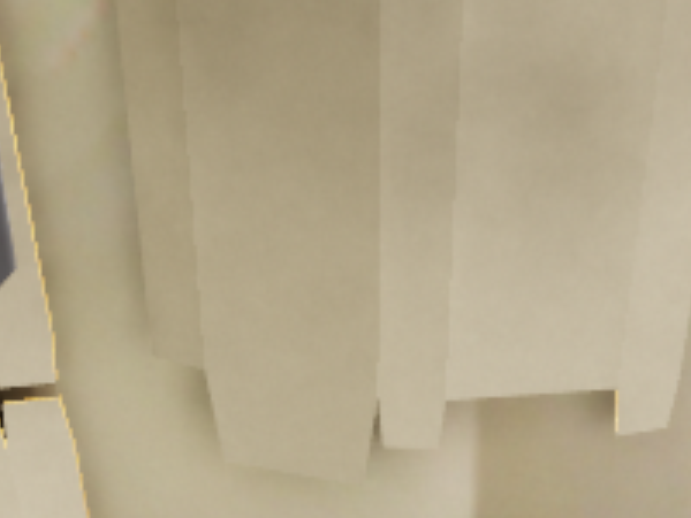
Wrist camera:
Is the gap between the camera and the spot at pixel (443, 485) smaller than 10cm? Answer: no
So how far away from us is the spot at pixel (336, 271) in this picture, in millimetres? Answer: 134mm
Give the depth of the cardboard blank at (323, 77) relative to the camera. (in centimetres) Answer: 12.1cm
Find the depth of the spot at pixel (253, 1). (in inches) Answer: 4.7in
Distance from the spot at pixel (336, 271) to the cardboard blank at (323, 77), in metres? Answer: 0.028m
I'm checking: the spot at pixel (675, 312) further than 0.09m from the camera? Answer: yes
